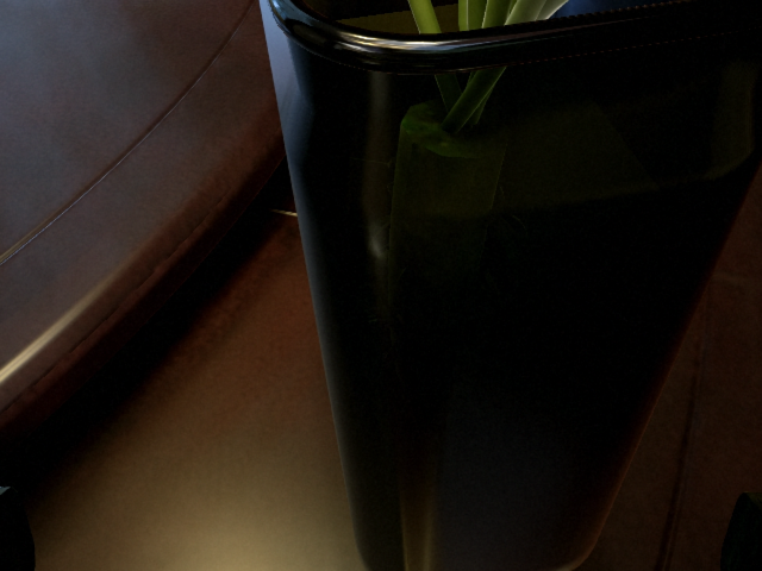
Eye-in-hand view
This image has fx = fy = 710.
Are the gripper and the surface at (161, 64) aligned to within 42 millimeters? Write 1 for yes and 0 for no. 0
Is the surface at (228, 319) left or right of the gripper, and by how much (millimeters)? 60 millimeters to the left or so.
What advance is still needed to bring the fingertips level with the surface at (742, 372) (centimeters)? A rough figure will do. Something like 14 centimeters.
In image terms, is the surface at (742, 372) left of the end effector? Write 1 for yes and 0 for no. 0
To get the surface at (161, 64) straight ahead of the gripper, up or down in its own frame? The gripper should go up.
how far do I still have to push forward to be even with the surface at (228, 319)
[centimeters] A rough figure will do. Something like 18 centimeters.
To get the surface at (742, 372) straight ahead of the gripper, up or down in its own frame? It's down.
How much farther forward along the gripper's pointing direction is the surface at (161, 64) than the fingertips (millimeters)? 268 millimeters in the pointing direction.
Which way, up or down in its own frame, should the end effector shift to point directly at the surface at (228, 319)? Shift down.
